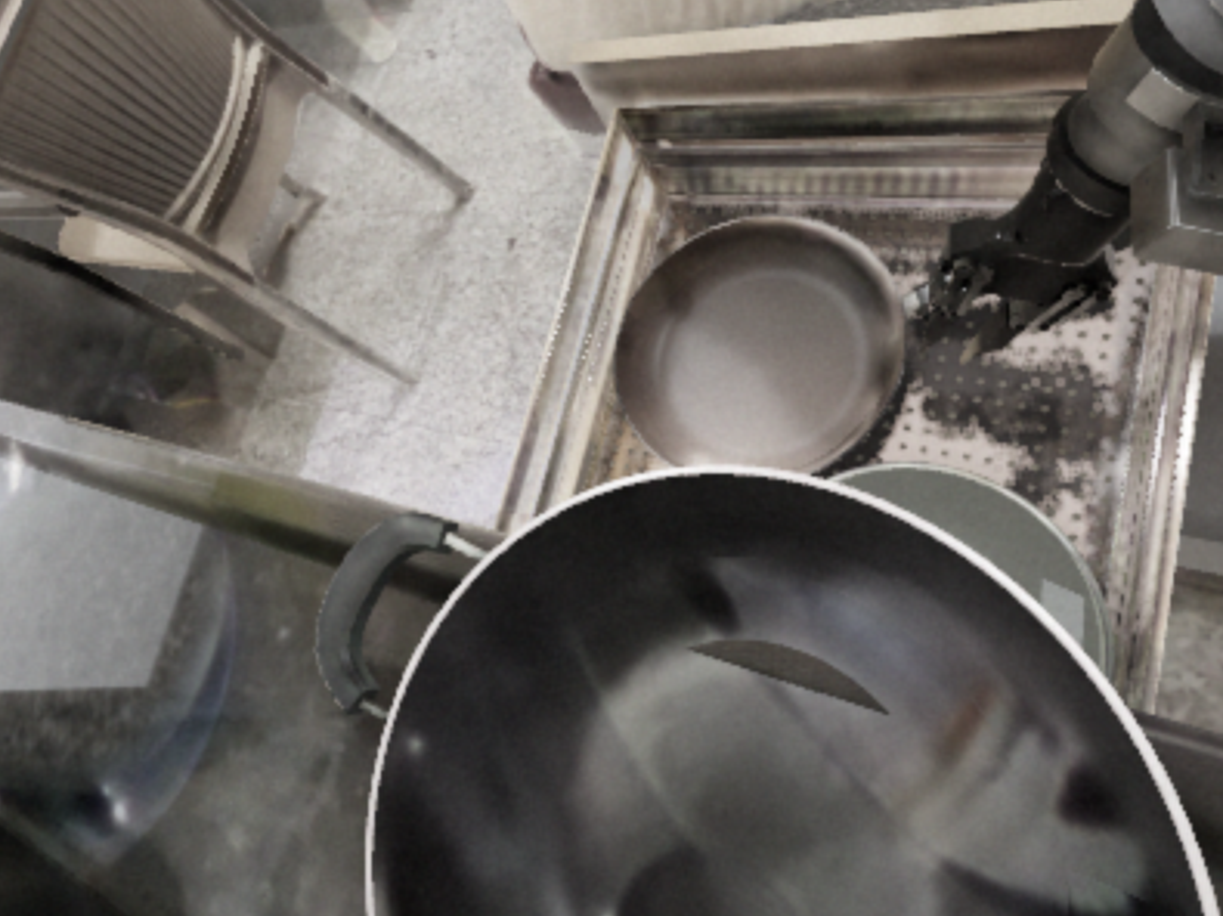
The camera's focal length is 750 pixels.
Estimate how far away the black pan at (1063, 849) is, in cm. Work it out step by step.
Real size ≈ 21.8 cm
Edges: (380, 745), (1147, 745)
Apparent size = 1147 − 380 = 767 px
Distance = focal length × real size / apparent size = 750 × 21.8 / 767 = 21.3 cm
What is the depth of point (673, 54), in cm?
56.6
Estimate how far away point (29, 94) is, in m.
0.794
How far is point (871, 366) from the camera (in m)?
0.610
